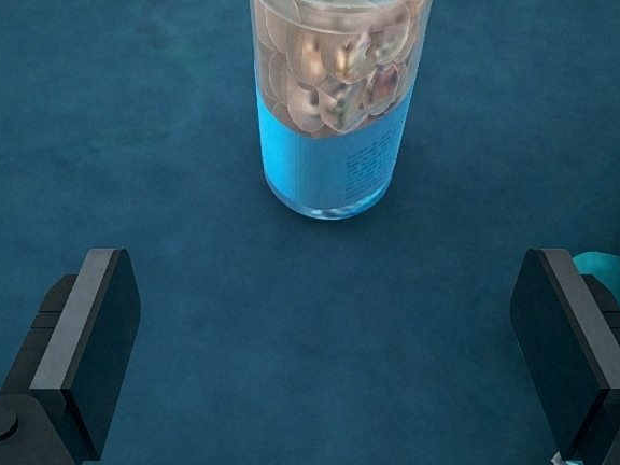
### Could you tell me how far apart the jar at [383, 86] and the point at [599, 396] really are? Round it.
4 in or so.

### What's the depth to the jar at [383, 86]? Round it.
I'd say 6 in.

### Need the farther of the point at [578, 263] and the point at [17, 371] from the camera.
Looks like the point at [578, 263].

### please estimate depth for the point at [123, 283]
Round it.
About 5 in from the camera.

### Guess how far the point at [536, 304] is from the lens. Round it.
About 5 in from the camera.

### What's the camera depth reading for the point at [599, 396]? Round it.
Maybe 4 in.

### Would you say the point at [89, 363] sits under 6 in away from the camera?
Yes

